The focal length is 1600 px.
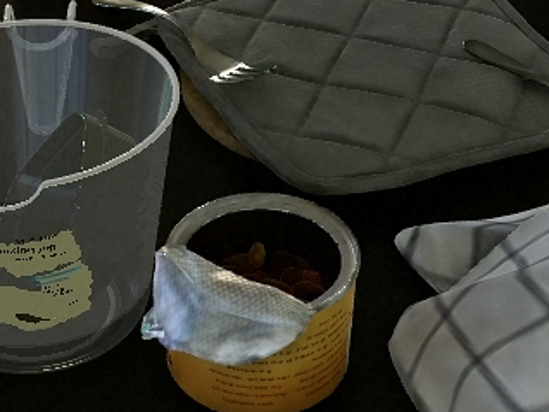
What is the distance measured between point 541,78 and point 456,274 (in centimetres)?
17.2

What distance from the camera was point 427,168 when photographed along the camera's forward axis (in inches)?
32.74

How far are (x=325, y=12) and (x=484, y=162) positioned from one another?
14.7 cm

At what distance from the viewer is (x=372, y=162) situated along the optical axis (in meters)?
0.829

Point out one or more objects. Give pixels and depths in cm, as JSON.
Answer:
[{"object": "opened can", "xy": [204, 319], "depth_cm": 66.5}, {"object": "grey pot holder", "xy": [346, 71], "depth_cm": 89.6}]

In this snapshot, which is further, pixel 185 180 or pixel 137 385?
pixel 185 180

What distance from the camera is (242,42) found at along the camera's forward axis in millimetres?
918

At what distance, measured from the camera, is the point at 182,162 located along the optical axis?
859mm

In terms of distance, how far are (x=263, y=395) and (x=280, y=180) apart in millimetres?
178

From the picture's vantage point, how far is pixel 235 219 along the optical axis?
743 mm

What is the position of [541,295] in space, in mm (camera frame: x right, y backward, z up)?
(115, -690, -39)

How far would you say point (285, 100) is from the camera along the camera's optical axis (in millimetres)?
871

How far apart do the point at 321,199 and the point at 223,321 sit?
0.186m

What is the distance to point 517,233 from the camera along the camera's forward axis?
0.744 metres

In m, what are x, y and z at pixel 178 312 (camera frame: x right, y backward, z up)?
(-0.040, -0.670, -0.044)

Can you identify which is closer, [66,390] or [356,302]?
[66,390]

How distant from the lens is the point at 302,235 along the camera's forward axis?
74.6cm
